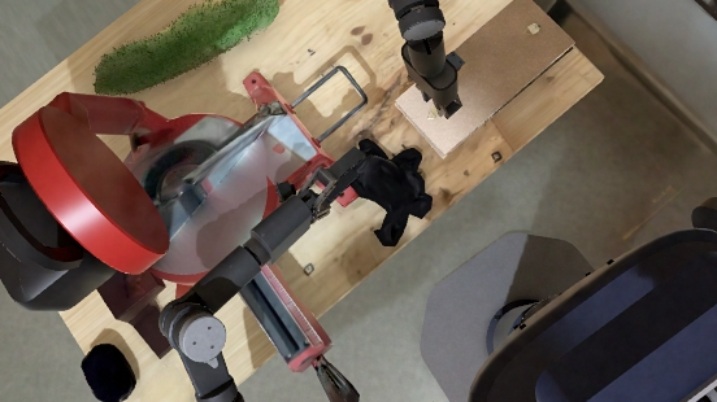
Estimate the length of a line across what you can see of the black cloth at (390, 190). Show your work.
Real size ~ 15.4 cm
Edge pixels: (381, 148), (401, 235)
Apparent size = sqrt((401 - 381)**2 + (235 - 148)**2) = 89 px
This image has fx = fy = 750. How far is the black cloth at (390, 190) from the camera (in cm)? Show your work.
Distance from the camera = focal length * real size / apparent size = 750 * 15.4 / 89 = 129.8 cm
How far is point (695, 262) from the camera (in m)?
0.483
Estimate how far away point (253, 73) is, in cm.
136.9
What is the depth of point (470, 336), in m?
1.924
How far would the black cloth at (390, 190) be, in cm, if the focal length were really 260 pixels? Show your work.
Distance from the camera = focal length * real size / apparent size = 260 * 15.4 / 89 = 45.0 cm
